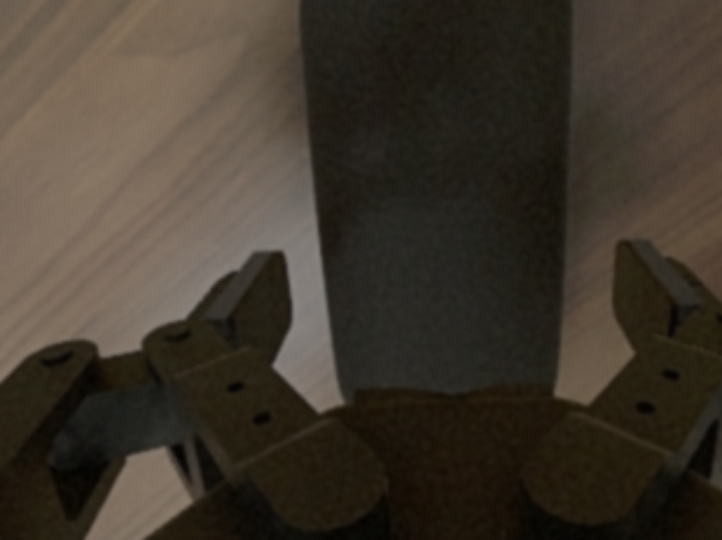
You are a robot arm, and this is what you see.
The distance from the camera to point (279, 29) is 6.6 inches.
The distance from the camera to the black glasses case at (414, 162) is 5.5 inches.
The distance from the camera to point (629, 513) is 2.2 inches.
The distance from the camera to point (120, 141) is 7.5 inches.
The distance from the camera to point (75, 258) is 8.4 inches.
